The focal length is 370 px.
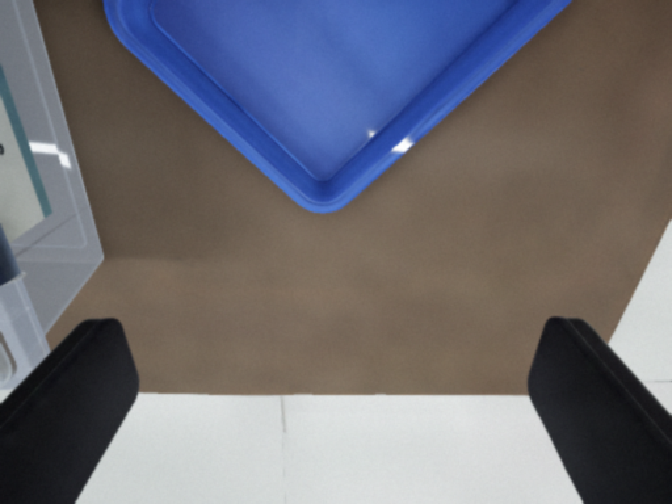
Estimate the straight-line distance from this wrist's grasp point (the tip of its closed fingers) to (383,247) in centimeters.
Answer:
36.0

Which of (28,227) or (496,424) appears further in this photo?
(496,424)

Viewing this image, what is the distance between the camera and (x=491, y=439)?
0.624m

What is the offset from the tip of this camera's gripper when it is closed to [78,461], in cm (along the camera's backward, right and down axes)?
(2.7, -4.3, 2.1)

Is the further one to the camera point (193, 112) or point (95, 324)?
point (193, 112)

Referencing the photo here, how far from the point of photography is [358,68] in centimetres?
35.1

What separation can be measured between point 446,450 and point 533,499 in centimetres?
24.5

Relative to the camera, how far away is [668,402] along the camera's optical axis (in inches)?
23.30

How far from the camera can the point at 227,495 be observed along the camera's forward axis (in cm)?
68.6

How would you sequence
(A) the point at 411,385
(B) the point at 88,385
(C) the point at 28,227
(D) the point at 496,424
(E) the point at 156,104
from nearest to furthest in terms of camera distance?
(B) the point at 88,385
(C) the point at 28,227
(E) the point at 156,104
(A) the point at 411,385
(D) the point at 496,424

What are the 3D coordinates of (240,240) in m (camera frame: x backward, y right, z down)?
(-0.438, -0.112, -0.013)

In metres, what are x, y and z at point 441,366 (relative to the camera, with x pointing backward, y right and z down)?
(-0.540, 0.153, 0.166)

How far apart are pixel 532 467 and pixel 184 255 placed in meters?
0.688

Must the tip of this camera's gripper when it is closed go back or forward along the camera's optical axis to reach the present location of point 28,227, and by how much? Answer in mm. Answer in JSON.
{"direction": "forward", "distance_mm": 216}

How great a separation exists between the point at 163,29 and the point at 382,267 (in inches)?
12.90

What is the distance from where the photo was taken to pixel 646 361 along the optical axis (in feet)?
1.800

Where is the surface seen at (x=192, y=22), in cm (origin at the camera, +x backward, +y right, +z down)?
(-33.1, -12.7, -20.3)

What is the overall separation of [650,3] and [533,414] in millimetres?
549

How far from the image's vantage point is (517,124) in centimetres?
38.5

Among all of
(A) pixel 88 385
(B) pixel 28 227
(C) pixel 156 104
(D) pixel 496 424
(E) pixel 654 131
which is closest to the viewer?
(A) pixel 88 385

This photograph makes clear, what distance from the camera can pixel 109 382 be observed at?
73 mm

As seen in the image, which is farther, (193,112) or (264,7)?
(193,112)

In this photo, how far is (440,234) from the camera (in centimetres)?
44.0

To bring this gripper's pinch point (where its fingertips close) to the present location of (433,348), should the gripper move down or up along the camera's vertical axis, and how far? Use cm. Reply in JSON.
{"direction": "down", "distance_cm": 12.0}

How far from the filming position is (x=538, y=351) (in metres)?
0.079

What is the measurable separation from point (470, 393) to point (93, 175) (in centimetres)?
57.4

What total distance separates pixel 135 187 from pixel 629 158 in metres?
0.535
